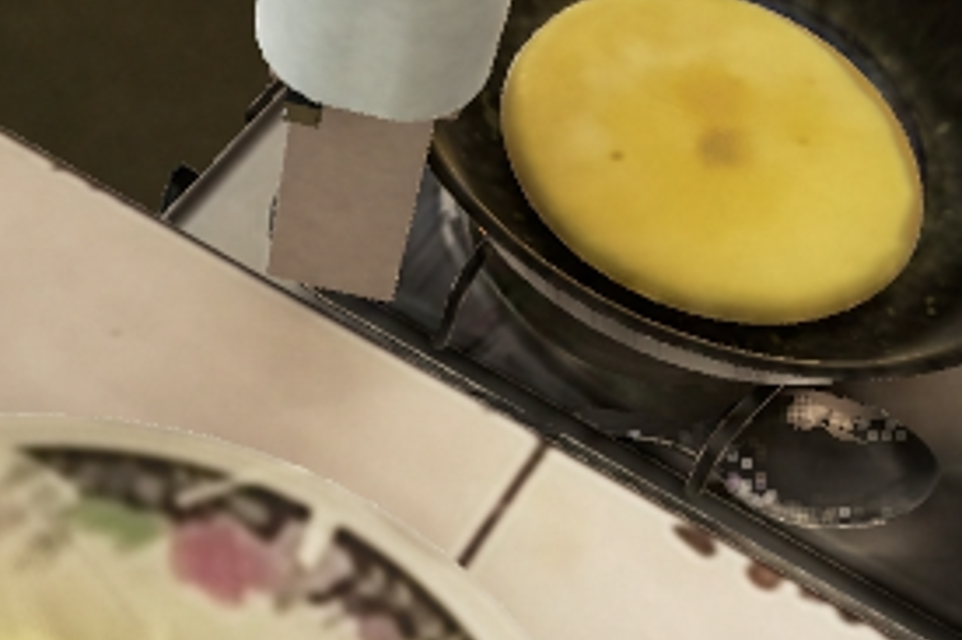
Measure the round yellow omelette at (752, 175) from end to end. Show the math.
Actual size ~ 13.8 cm
Endpoints: (514, 56), (912, 255)
Size in pixels = sqrt((912 - 514)**2 + (255 - 56)**2) = 445 px
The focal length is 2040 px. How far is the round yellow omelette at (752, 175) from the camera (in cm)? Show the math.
Distance = focal length * actual size / size in pixels = 2040 * 13.8 / 445 = 63.3 cm
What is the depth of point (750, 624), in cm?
48.0
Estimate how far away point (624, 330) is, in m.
0.564
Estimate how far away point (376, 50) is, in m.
0.362
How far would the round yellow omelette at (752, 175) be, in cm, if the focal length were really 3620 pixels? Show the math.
Distance = focal length * actual size / size in pixels = 3620 * 13.8 / 445 = 112.3 cm
